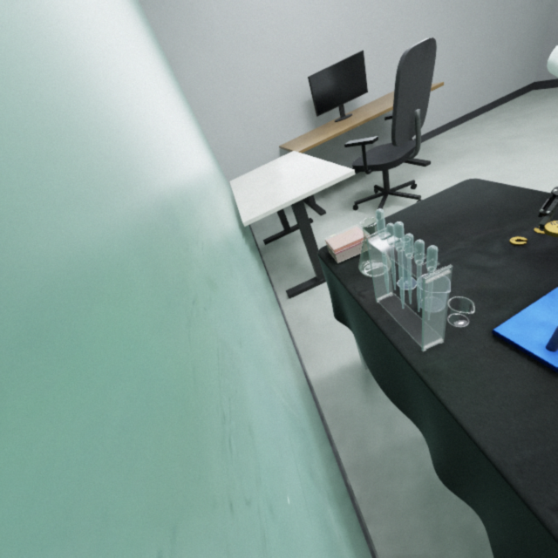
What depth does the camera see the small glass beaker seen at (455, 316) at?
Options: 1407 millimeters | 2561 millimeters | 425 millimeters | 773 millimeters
425 millimeters
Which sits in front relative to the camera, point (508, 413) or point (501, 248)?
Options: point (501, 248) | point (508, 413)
point (508, 413)
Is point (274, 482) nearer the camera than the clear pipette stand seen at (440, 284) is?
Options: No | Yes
Yes
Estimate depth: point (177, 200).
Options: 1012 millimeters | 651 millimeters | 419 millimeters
419 millimeters
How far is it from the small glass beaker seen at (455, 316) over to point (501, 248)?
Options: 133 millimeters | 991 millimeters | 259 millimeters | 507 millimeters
259 millimeters
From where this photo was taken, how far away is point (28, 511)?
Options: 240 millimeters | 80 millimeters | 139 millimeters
80 millimeters
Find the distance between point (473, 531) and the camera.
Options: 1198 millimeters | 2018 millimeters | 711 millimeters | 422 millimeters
711 millimeters
